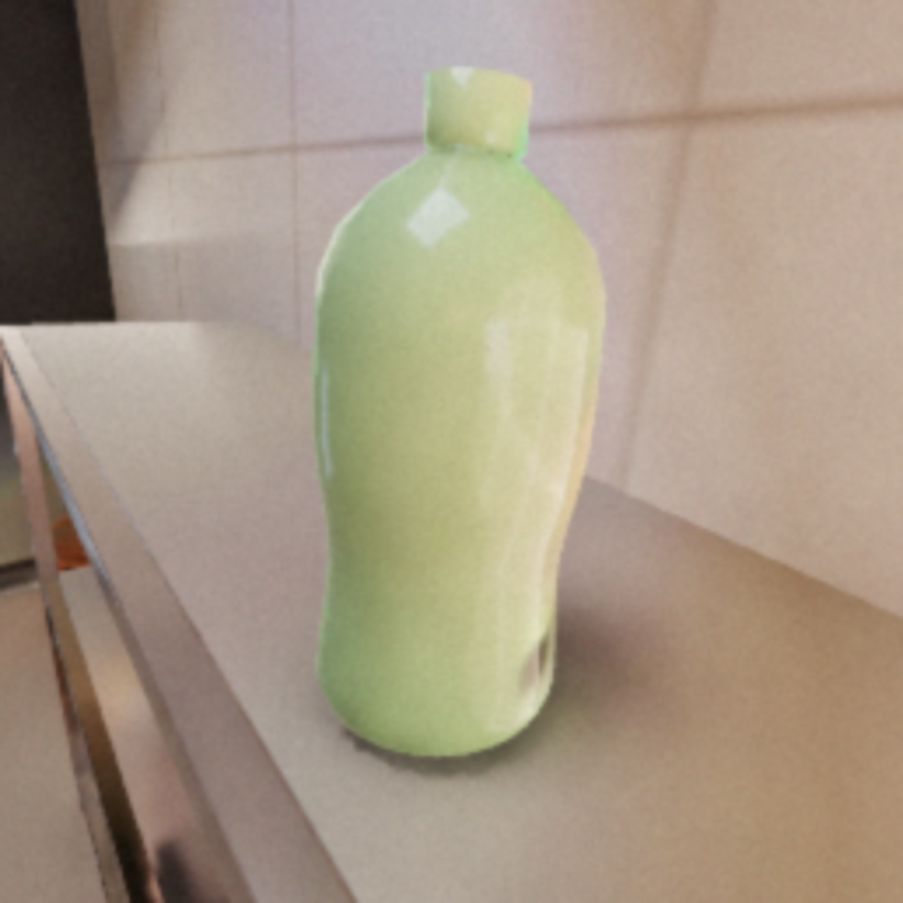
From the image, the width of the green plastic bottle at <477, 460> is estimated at 0.090 m.
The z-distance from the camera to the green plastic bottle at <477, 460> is 0.171 m.
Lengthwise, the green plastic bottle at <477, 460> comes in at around 0.217 m.
